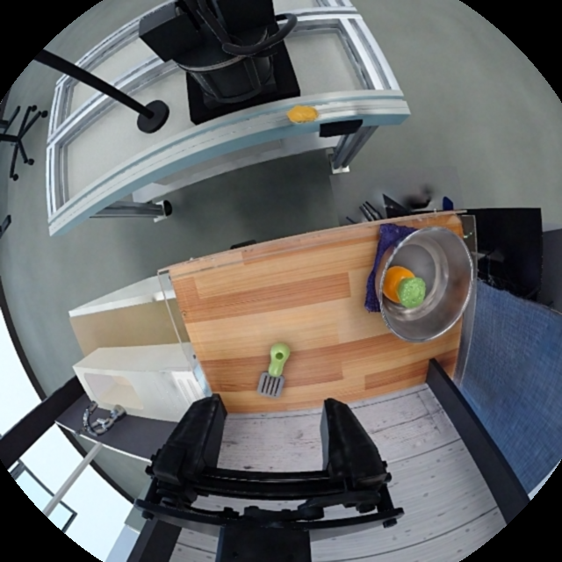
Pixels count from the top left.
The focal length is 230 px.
Tell me which way, left or right, the TCP should go for the toy. Reply in plain English. Answer: Hmm, right.
Estimate the sideways and vertical offset of point [208, 65] from the gripper's line of sight. Use meters. Reply in plain English. Answer: Translate 0.057 m left and 0.237 m up.
Which one are the fingertips closer to: the spatula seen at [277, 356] or the silver metal vessel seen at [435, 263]? Reply in plain English. Answer: Closest is the spatula.
how far ahead along the gripper direction is the toy
Use meters. Reply in plain English. Answer: 0.103 m ahead.
